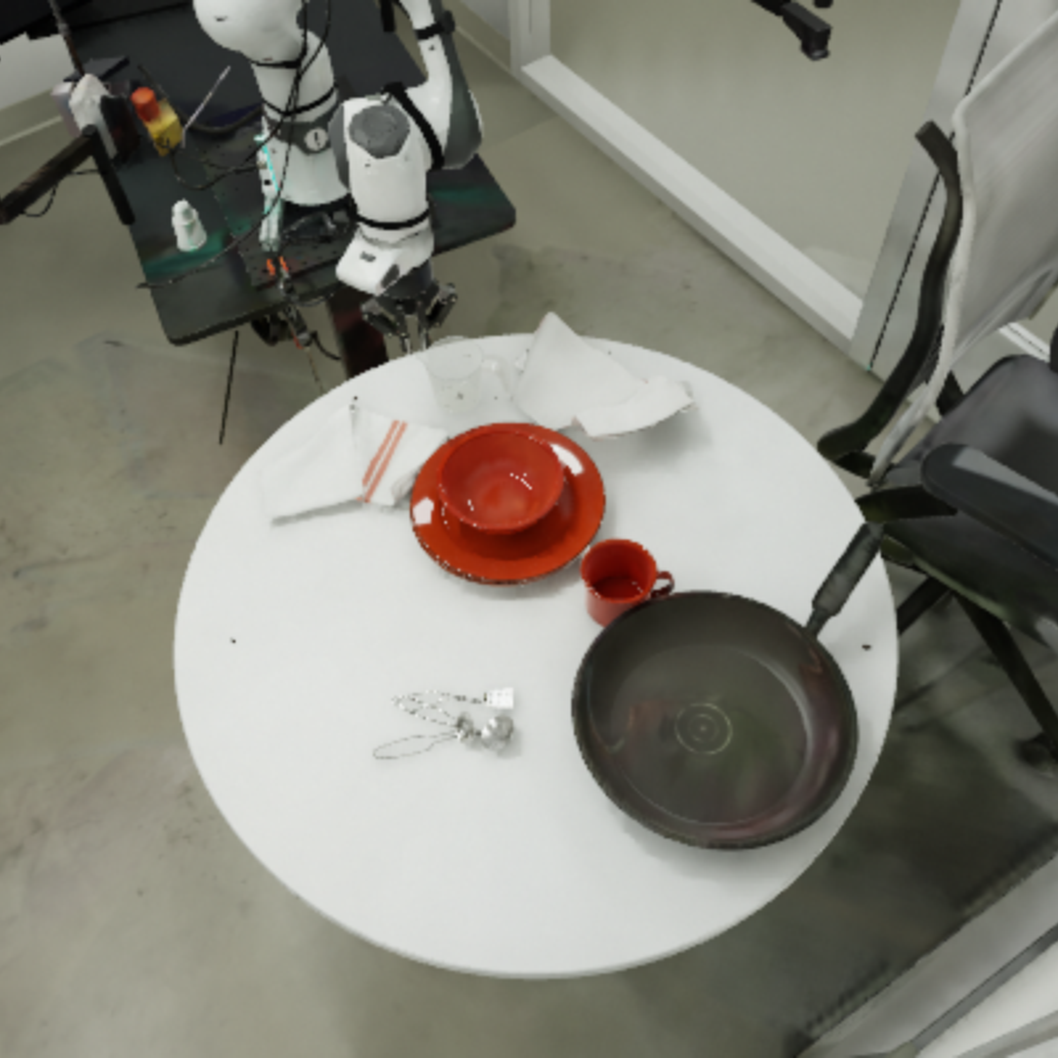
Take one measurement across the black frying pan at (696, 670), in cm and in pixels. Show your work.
Actual size ≈ 29.8 cm
Edges: (713, 590), (800, 833)
Size in the image = sqrt((800 - 713)^2 + (833 - 590)^2) = 258 px
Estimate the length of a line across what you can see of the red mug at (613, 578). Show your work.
Actual size ≈ 9.5 cm
Edges: (584, 593), (654, 558)
Size in the image = sqrt((654 - 584)^2 + (593 - 558)^2) = 78 px
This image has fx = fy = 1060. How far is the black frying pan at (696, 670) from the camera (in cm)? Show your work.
Distance from the camera = focal length * actual size / size in the image = 1060 * 29.8 / 258 = 122.4 cm
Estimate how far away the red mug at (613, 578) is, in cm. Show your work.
Distance from the camera = focal length * actual size / size in the image = 1060 * 9.5 / 78 = 129.1 cm
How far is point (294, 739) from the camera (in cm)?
128.5
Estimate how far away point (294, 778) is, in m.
1.257
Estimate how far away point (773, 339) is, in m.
2.545
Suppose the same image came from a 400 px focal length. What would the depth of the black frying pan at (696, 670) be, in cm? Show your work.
Distance from the camera = focal length * actual size / size in the image = 400 * 29.8 / 258 = 46.2 cm
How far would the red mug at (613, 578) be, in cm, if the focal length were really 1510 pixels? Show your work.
Distance from the camera = focal length * actual size / size in the image = 1510 * 9.5 / 78 = 183.9 cm
